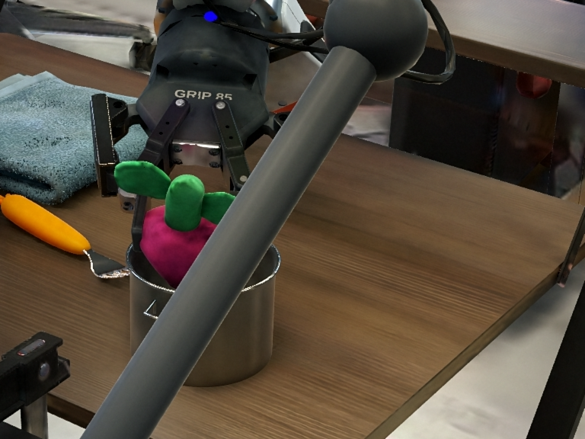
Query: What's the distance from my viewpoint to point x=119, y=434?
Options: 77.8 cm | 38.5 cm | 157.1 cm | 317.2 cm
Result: 38.5 cm
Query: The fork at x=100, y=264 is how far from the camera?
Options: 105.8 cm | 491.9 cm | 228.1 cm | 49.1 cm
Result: 105.8 cm
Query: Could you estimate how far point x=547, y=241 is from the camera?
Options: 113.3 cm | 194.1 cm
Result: 113.3 cm
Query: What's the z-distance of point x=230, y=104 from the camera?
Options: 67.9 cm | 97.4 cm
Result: 97.4 cm
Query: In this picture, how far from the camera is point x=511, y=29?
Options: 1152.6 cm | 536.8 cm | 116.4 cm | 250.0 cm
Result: 116.4 cm
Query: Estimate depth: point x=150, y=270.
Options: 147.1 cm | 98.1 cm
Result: 98.1 cm
